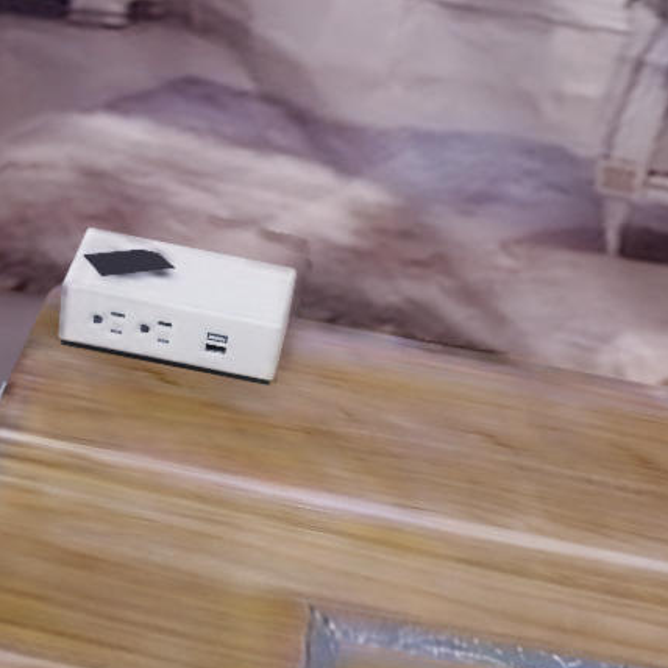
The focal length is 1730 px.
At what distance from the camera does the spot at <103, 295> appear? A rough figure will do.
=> 108 centimetres.
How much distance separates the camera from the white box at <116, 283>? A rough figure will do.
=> 109 centimetres.
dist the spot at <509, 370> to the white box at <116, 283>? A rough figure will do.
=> 27 centimetres.
